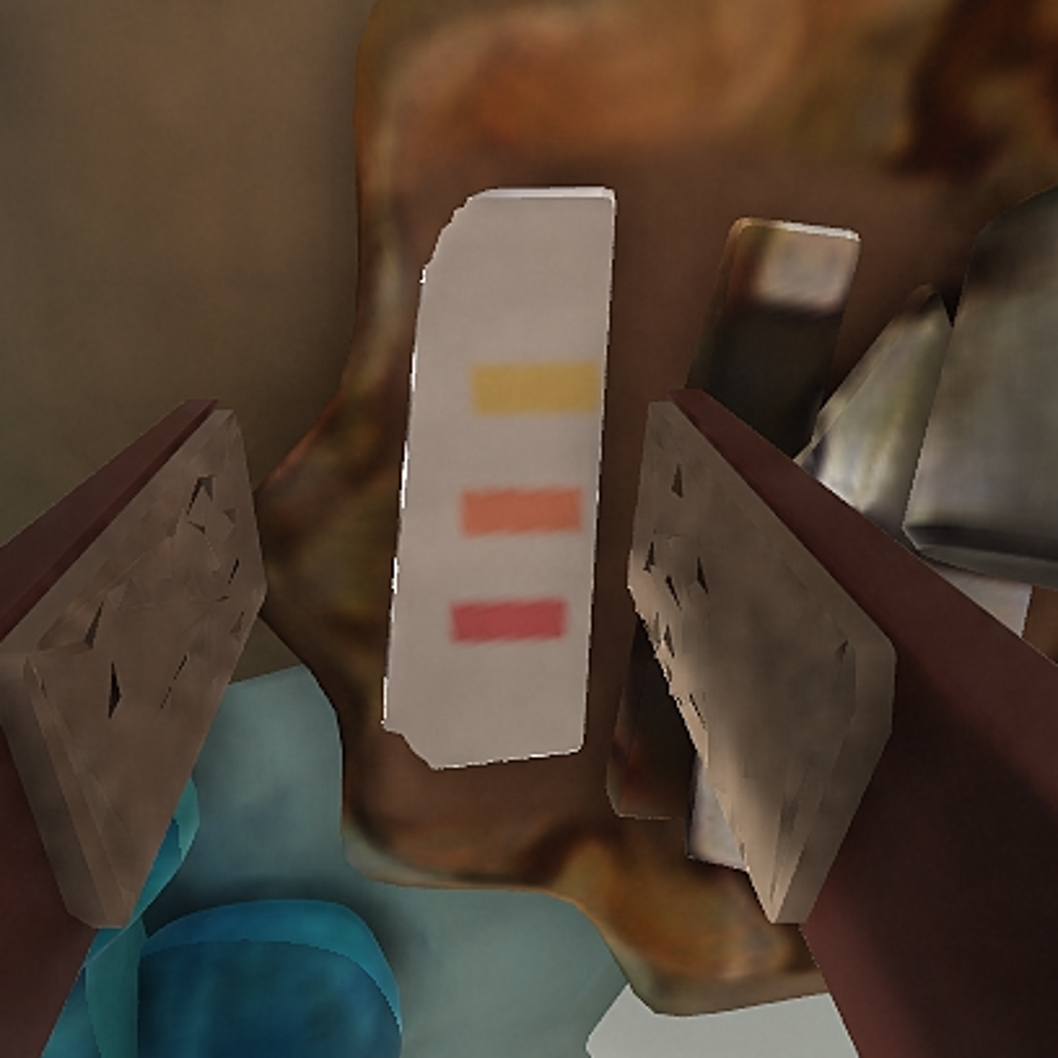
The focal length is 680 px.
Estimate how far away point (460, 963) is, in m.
0.139
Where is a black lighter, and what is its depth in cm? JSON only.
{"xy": [776, 364], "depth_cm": 9.1}
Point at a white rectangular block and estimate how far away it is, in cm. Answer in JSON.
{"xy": [486, 418], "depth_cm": 8.2}
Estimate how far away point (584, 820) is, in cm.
11.3
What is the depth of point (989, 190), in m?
0.088
